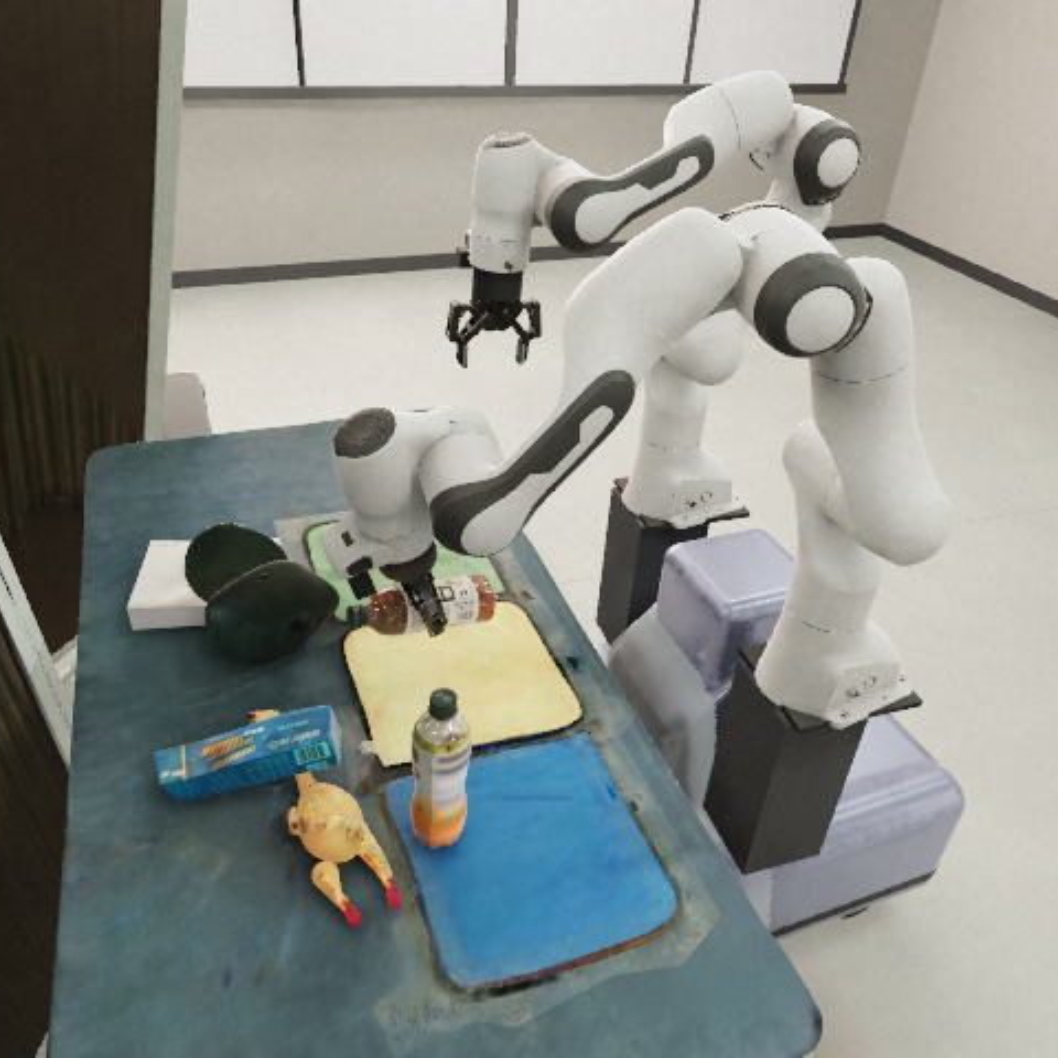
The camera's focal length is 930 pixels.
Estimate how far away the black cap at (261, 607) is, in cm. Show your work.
True size ≈ 21.9 cm
Edges: (187, 551), (305, 641)
Size in the image = √((305 − 187)² + (641 − 551)²) = 148 px
Distance from the camera = focal length × true size / size in the image = 930 × 21.9 / 148 = 137.6 cm
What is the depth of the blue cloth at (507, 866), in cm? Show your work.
True size ≈ 28.2 cm
Edges: (414, 895), (643, 826)
Size in the image = √((643 − 414)² + (895 − 826)²) = 239 px
Distance from the camera = focal length × true size / size in the image = 930 × 28.2 / 239 = 109.7 cm
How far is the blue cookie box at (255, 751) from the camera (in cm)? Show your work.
True size ≈ 21.4 cm
Edges: (158, 774), (341, 731)
Size in the image = √((341 − 158)² + (774 − 731)²) = 188 px
Distance from the camera = focal length × true size / size in the image = 930 × 21.4 / 188 = 105.9 cm
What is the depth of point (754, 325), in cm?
91.4
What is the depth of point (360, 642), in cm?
135.9
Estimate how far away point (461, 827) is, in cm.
107.2
